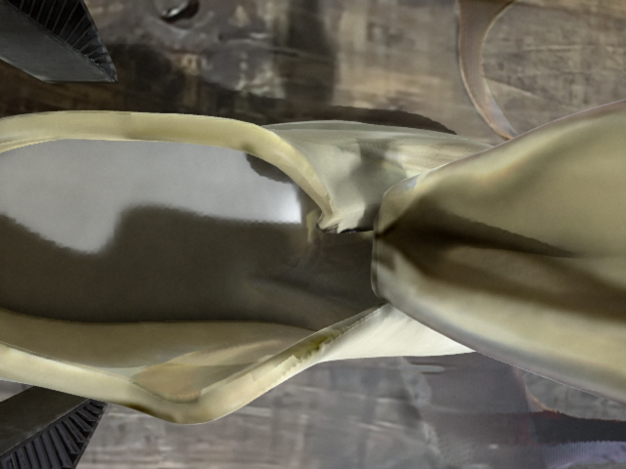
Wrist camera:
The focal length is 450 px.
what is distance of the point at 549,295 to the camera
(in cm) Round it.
11
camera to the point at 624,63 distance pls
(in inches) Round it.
11
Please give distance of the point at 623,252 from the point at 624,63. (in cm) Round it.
22
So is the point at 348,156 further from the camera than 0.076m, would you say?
yes
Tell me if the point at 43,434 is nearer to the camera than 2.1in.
no
